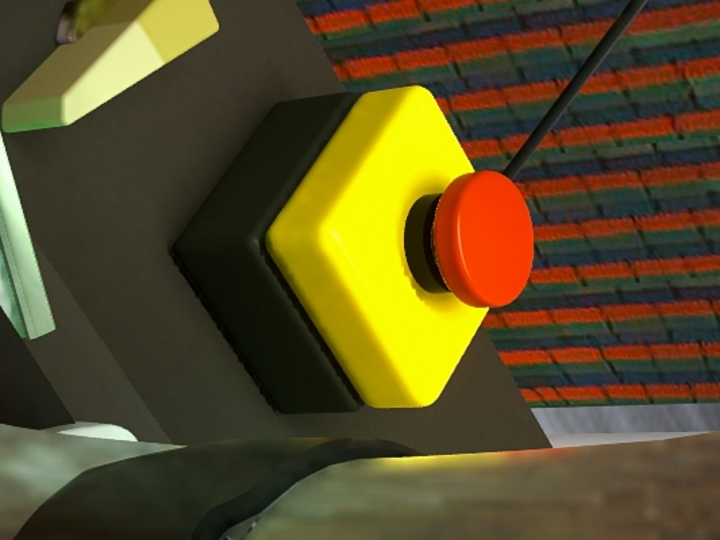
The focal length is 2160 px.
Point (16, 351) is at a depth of 521 millimetres.
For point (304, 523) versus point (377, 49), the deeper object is point (377, 49).
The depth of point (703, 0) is 1293 millimetres.
